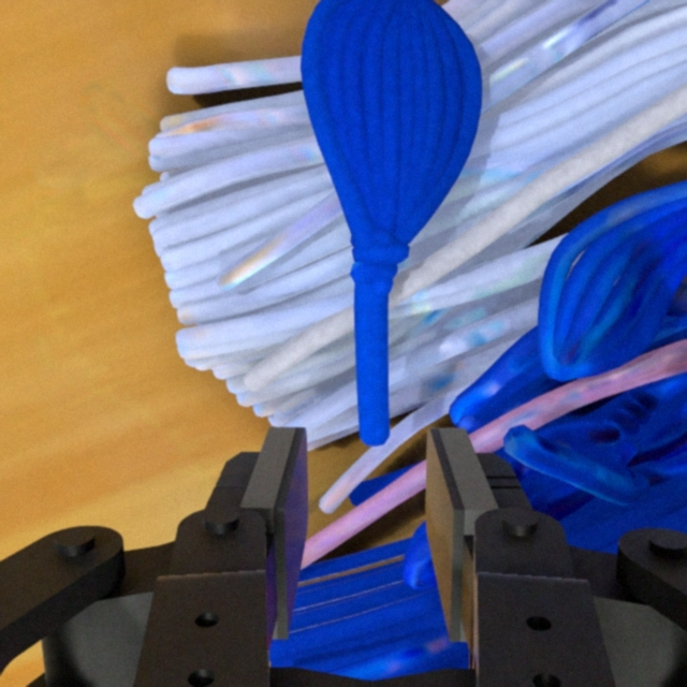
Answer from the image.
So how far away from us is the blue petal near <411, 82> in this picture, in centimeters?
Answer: Roughly 17.9 centimeters from the viewpoint.
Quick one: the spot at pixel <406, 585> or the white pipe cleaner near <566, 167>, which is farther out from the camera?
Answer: The spot at pixel <406, 585> lies farther out.
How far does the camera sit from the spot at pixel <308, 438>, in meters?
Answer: The camera is 0.233 meters from the spot at pixel <308, 438>.
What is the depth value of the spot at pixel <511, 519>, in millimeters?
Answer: About 111 millimeters from the camera.
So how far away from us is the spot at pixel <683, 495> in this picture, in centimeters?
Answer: Roughly 21.6 centimeters from the viewpoint.
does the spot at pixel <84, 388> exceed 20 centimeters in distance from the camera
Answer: Yes
